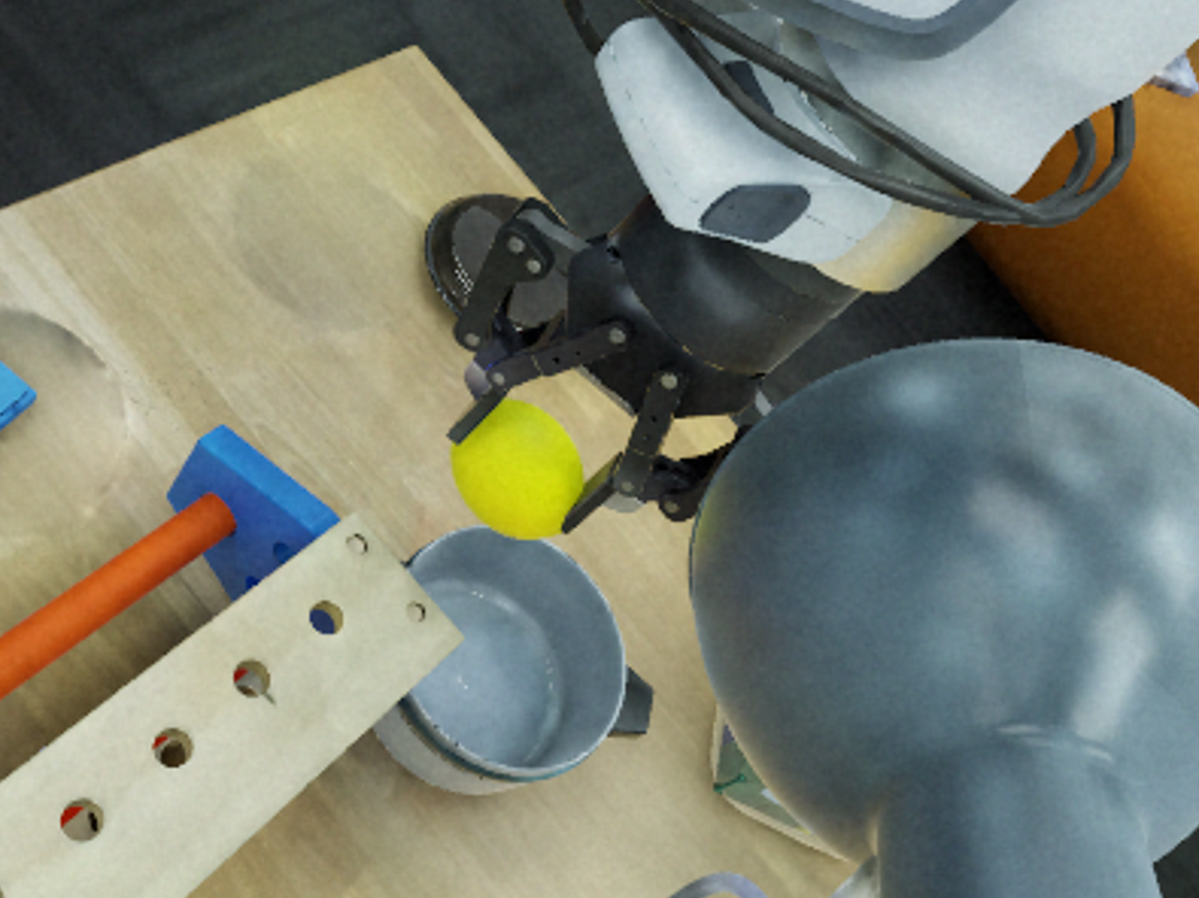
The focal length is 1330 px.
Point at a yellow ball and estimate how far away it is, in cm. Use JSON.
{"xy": [535, 471], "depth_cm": 53.5}
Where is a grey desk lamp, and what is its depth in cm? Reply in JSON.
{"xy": [997, 720], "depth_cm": 28.8}
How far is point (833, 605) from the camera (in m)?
0.313
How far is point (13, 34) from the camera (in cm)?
168.4
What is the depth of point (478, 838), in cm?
64.1
